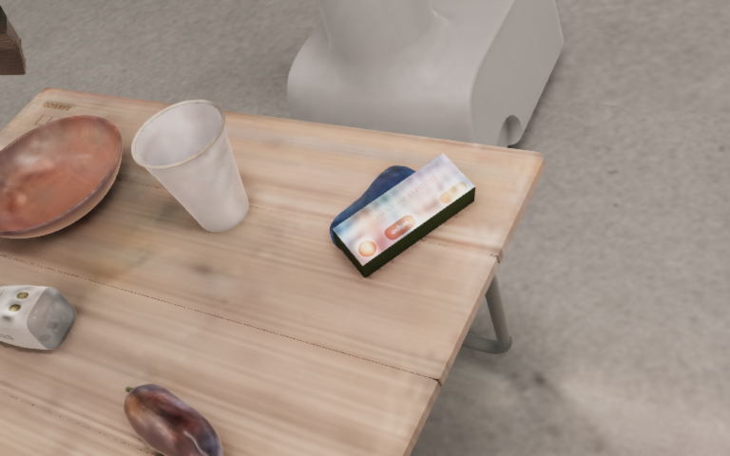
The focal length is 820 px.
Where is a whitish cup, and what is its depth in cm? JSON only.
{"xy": [178, 132], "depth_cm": 92.2}
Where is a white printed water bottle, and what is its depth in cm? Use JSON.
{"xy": [20, 313], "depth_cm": 85.6}
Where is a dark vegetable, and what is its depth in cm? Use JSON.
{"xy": [167, 412], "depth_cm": 73.5}
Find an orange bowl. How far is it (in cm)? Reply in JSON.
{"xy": [71, 173], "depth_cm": 108.5}
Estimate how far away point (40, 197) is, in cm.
106.8
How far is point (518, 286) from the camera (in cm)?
133.2
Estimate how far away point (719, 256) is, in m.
1.268
